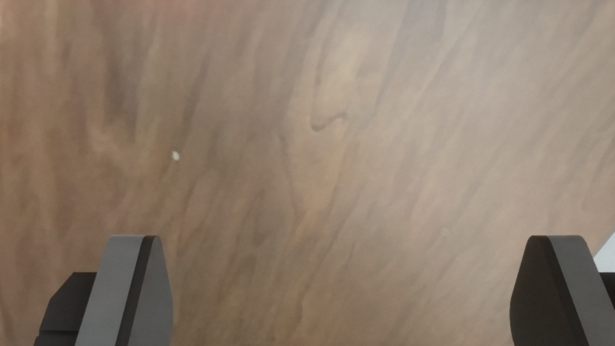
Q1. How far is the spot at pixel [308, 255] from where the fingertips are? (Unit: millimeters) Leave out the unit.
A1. 381

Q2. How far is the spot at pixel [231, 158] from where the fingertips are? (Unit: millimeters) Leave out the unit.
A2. 337

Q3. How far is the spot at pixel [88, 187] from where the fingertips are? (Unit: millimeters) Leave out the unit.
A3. 380

